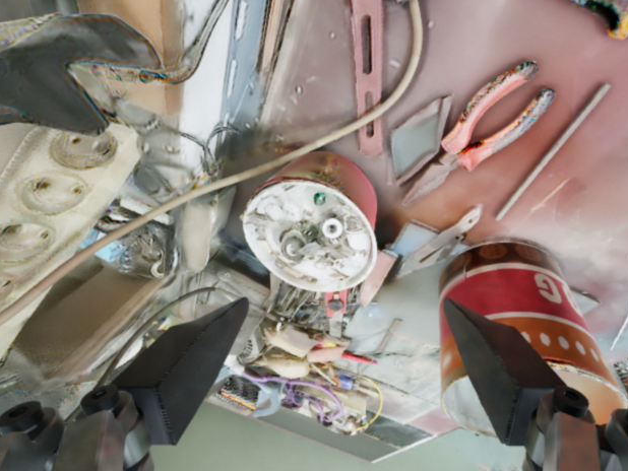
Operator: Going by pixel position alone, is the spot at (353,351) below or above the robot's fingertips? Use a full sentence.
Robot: In the camera image, the spot at (353,351) is below the robot's fingertips.
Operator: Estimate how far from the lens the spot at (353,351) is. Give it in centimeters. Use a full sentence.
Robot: The spot at (353,351) has a depth from the camera of 55.1 cm.
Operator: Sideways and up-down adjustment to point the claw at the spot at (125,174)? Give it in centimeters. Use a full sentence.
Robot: Depth aside, aligning with the spot at (125,174) needs a move of 19.4 cm to the left and 4.5 cm up.
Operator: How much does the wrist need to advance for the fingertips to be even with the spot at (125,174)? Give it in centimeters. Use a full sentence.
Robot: The fingertips would draw even with the spot at (125,174) after a forward move of 13.5 cm.
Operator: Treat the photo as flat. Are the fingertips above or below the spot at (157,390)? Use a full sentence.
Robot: The fingertips appear above the spot at (157,390) in the photo.
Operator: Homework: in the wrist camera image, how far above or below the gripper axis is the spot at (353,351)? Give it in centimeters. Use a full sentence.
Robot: Viewed through the wrist-mounted camera, the spot at (353,351) is displaced vertically from the gripper's boresight by 29.9 cm down.
